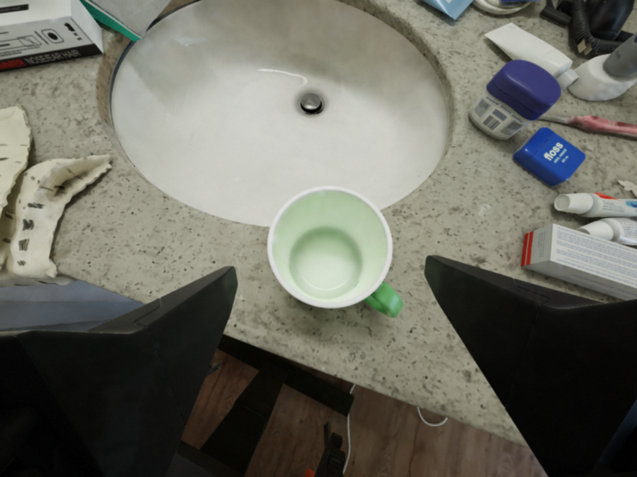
Question: what is distance of the toothbrush charger located at (x=590, y=83) to the camera
Use mm.
Answer: approx. 262 millimetres

Question: Does the camera see the blue floss box located at (x=558, y=157) at a greater distance than the white long box located at (x=607, y=271)?
Answer: yes

Question: What distance is the blue lidded container located at (x=491, y=112) from the camera at, in mm?
Answer: approx. 244 millimetres

